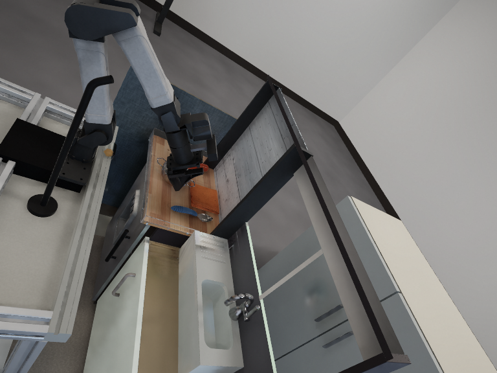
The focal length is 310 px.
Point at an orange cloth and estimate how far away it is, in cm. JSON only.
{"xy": [206, 201], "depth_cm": 100.9}
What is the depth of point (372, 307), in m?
0.497
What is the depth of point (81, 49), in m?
0.626
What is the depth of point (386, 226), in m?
1.347
